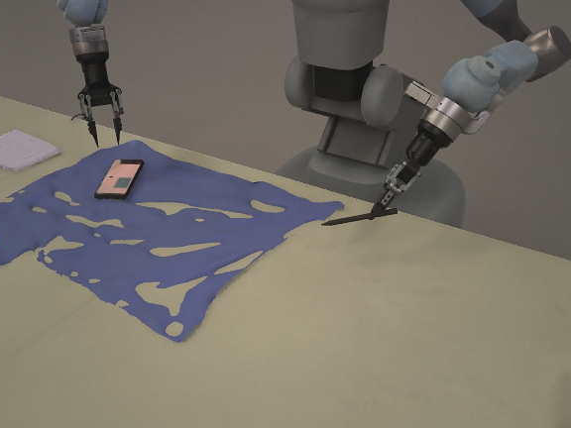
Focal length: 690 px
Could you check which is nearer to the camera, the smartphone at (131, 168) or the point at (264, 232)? The point at (264, 232)
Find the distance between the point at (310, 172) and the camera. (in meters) 1.90 m
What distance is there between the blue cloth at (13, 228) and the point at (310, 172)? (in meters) 0.81 m
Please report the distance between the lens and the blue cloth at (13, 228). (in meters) 1.43 m
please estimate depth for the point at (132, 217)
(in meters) 1.45 m
